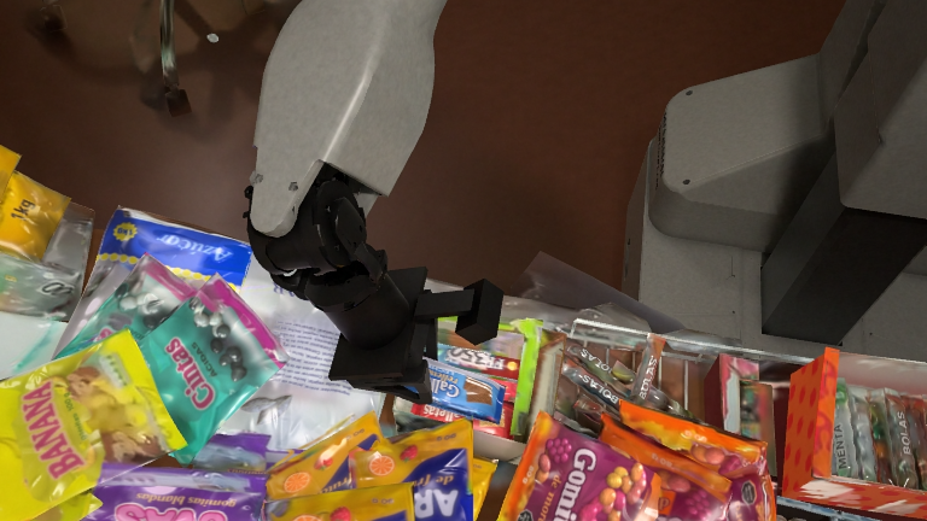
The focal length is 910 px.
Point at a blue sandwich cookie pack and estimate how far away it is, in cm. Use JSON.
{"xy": [450, 393], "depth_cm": 79.8}
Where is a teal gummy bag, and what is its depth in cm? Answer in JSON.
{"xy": [198, 363], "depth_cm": 77.2}
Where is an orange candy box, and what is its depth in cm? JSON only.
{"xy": [895, 374], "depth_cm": 78.7}
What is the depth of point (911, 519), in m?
0.79
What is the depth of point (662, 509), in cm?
68.4
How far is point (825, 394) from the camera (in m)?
0.74
